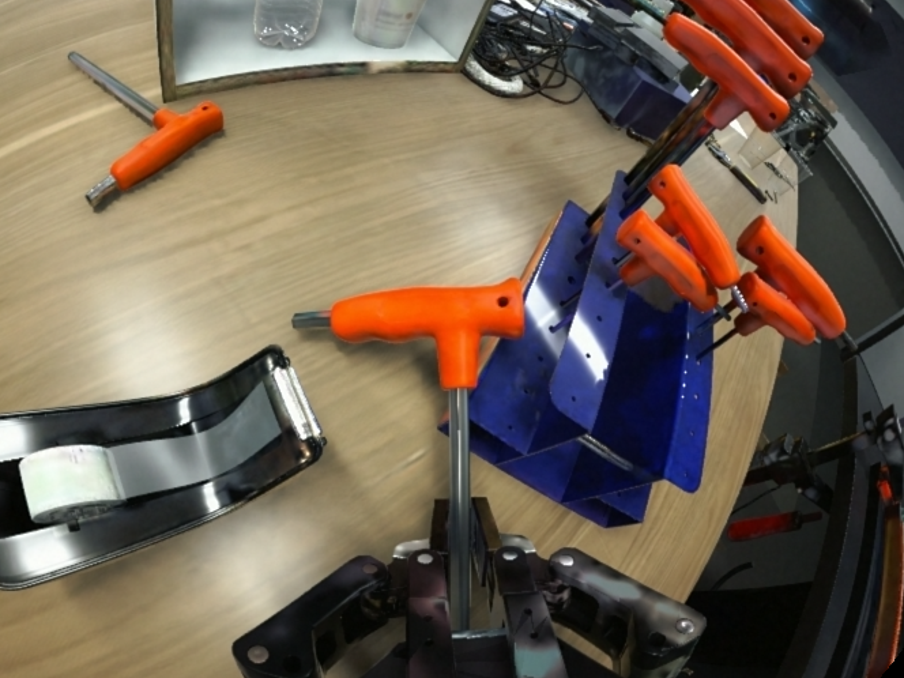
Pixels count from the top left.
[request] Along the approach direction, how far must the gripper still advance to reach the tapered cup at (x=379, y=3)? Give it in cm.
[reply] That'd be 19 centimetres.
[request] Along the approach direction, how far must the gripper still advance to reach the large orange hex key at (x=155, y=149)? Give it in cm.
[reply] That'd be 7 centimetres.
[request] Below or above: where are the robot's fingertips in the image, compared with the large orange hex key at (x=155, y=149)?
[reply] In the image, the robot's fingertips are below the large orange hex key at (x=155, y=149).
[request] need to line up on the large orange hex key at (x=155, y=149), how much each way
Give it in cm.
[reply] 19 centimetres left and 19 centimetres up.
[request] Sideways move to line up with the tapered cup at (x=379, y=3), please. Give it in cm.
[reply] Around 6 centimetres left.
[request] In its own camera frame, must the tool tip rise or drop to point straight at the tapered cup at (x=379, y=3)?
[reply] Up from the camera's view.
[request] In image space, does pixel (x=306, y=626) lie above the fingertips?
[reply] No.
